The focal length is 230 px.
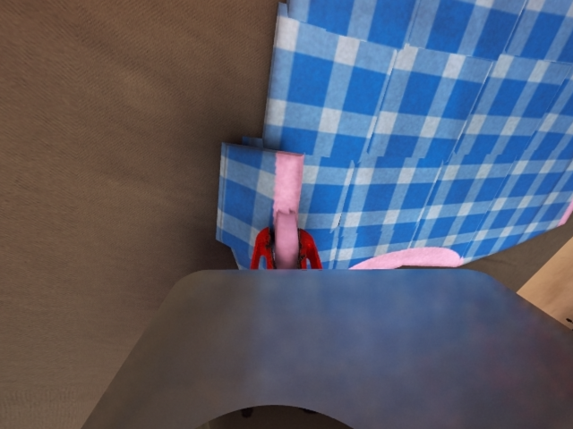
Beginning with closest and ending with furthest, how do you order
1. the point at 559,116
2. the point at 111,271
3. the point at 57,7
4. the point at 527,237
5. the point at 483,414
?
the point at 483,414
the point at 57,7
the point at 111,271
the point at 559,116
the point at 527,237

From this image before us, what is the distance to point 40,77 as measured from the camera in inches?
4.15

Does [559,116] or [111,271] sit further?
[559,116]

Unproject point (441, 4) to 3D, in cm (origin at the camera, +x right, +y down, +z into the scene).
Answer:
(9.3, -12.8, 14.4)

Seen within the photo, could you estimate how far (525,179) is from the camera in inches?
9.83

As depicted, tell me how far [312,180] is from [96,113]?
139 millimetres

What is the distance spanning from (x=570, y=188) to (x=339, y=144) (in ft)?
1.02

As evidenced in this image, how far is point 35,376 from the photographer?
0.618 ft

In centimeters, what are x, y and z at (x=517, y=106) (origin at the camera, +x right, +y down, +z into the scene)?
(18.9, -8.9, 20.0)

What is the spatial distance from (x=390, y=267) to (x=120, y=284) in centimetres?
25.8

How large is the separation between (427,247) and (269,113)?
222 millimetres

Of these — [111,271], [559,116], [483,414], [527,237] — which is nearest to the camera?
[483,414]

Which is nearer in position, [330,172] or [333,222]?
[330,172]

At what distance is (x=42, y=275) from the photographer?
0.492ft

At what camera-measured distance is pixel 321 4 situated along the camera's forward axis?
0.12m

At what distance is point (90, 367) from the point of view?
0.20 metres

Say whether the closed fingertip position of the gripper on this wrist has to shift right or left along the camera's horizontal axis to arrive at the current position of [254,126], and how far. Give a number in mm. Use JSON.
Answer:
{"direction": "left", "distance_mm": 20}

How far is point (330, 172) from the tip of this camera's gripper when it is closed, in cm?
6.9

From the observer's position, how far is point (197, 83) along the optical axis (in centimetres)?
12.7

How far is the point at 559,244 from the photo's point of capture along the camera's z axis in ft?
1.16

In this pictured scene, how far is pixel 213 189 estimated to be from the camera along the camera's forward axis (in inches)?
6.25

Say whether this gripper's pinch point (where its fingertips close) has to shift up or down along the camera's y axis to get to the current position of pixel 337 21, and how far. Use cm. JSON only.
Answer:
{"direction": "up", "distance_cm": 12.4}

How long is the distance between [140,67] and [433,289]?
15.6 cm

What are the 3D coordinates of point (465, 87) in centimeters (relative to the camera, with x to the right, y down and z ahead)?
(13.1, -9.4, 17.6)

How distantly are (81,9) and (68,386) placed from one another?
30.4 cm

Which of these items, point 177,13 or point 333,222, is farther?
point 333,222

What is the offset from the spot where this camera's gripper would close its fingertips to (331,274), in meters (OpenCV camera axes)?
(0.007, -0.007, -0.111)
